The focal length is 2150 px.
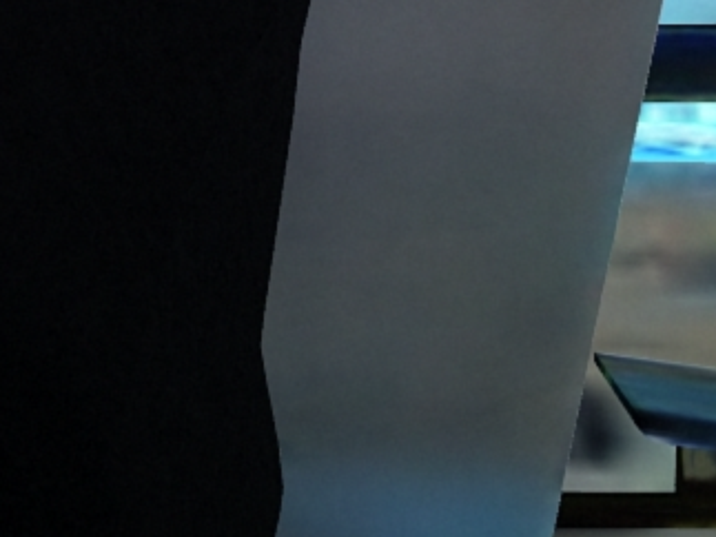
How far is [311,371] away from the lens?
6.215ft

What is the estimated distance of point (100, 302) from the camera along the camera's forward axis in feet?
0.386

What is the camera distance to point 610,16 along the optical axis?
1404 millimetres

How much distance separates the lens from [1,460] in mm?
112

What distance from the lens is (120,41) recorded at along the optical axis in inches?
5.65

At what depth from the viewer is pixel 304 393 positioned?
1.939m

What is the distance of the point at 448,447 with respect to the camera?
200.3 cm

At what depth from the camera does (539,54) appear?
144.3cm

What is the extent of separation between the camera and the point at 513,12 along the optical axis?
1.402 m

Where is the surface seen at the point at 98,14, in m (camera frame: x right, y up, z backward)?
(-0.017, 0.017, -0.142)
